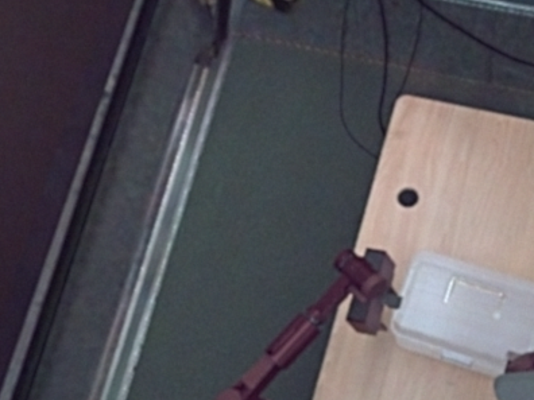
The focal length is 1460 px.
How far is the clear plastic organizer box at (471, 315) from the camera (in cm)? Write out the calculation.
Actual size ≈ 21.4 cm
Endpoints: (456, 364), (486, 267)
Apparent size = sqrt((486 - 456)^2 + (364 - 267)^2) = 102 px
Distance from the camera = focal length * actual size / apparent size = 1460 * 21.4 / 102 = 306.3 cm
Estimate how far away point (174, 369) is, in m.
3.913
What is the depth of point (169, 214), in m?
4.022
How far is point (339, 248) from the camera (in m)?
3.955
